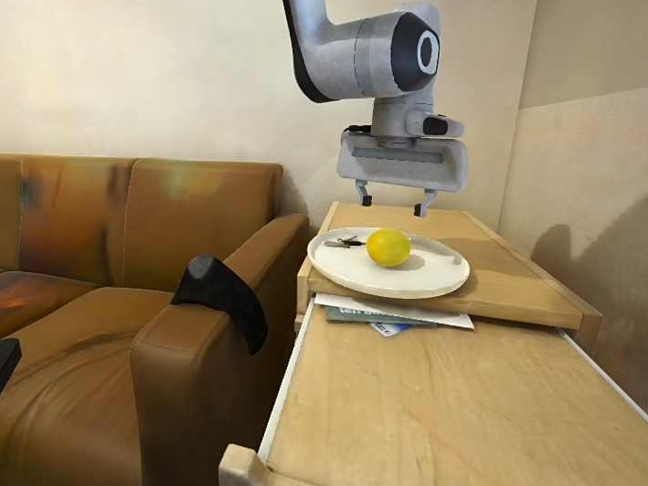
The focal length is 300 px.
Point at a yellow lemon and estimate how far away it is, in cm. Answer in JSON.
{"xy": [395, 252], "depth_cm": 47.1}
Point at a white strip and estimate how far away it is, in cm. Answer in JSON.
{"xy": [368, 305], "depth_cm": 44.2}
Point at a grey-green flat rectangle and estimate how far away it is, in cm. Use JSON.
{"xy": [347, 315], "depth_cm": 42.3}
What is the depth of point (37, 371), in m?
0.615
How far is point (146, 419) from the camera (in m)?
0.373
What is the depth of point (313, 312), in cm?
44.1
